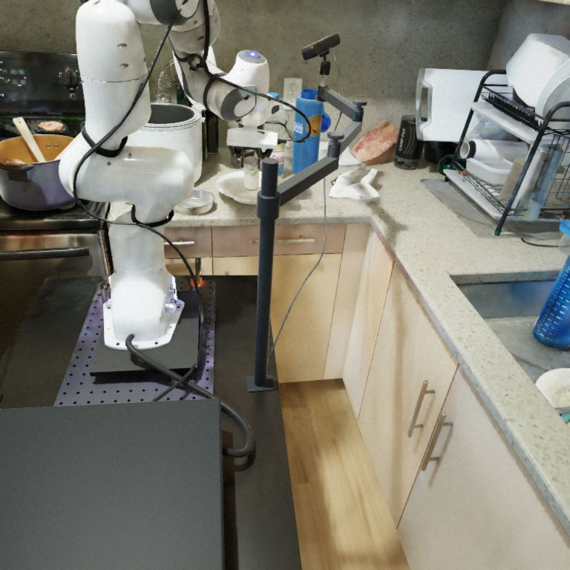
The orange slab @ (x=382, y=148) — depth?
1.79m, roughly.
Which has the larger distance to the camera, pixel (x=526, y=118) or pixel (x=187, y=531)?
That would be pixel (x=526, y=118).
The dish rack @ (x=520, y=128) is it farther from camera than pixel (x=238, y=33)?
No.
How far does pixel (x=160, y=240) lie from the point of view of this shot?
Looks like 1.01m.
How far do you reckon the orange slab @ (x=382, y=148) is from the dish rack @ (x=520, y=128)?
~0.52m
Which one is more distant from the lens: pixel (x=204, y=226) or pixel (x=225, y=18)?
The more distant is pixel (x=225, y=18).
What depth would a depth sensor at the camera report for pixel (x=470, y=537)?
Roughly 1.01m.
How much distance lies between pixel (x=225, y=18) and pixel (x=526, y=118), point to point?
That's roughly 1.04m.
